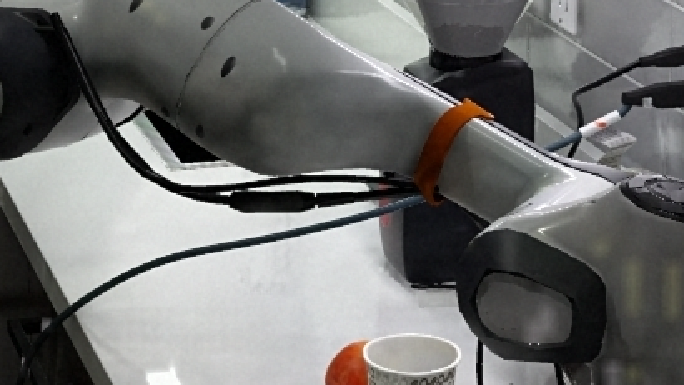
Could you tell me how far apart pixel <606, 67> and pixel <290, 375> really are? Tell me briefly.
~0.56 m
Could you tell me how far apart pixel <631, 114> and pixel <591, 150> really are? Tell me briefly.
~0.10 m
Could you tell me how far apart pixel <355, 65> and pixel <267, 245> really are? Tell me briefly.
~1.05 m
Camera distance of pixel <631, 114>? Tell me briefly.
Close to 2.54 m.
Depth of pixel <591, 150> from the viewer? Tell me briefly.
Approximately 2.63 m.
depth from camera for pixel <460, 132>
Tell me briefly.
1.63 m or so.
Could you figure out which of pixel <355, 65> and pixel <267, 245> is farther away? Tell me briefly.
Pixel <267, 245> is farther.
